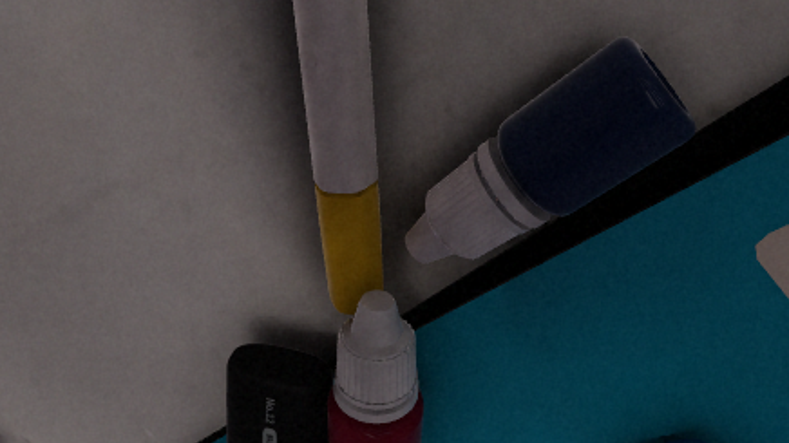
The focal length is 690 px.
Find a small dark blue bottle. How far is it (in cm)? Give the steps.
Pixel: (603, 141)
Endpoints: (488, 206), (665, 79)
Size in pixels = sqrt((665 - 488)**2 + (206 - 79)**2) = 218 px
Real size ~ 3.5 cm
Depth = focal length * real size / size in pixels = 690 * 3.5 / 218 = 11.1 cm
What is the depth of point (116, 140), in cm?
14.9
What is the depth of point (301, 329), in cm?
16.9
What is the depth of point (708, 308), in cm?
12.9
